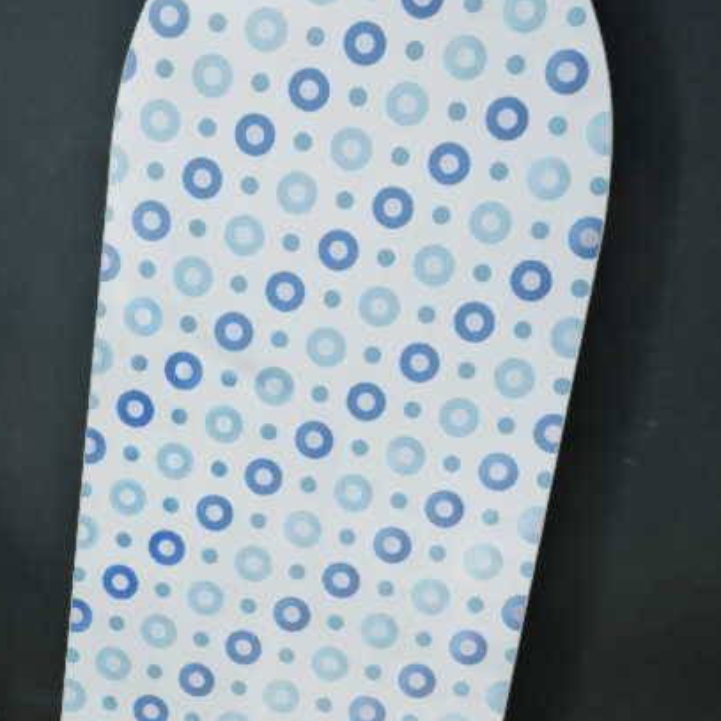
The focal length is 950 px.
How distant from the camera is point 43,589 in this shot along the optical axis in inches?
11.36

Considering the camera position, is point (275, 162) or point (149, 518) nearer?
point (275, 162)

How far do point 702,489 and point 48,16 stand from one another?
0.216m

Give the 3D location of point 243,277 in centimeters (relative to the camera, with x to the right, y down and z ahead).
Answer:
(-2.8, -2.0, 22.7)

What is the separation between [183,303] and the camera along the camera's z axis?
0.755 feet

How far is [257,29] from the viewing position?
8.51 inches

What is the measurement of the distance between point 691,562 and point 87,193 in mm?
195

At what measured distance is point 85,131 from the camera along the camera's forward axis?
0.261 meters

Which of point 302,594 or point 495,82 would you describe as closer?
point 495,82

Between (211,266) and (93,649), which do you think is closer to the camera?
(211,266)

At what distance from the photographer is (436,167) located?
21.5cm

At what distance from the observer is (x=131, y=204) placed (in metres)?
0.228

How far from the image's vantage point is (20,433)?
0.919ft

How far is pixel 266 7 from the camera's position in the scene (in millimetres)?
215

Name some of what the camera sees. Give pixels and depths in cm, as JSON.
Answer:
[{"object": "ironing board", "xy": [319, 330], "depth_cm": 22.6}]

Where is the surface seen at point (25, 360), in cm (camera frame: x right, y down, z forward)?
(-9.5, 0.0, 27.6)

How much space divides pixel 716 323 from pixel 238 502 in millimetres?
132

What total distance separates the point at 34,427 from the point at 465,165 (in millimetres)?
149
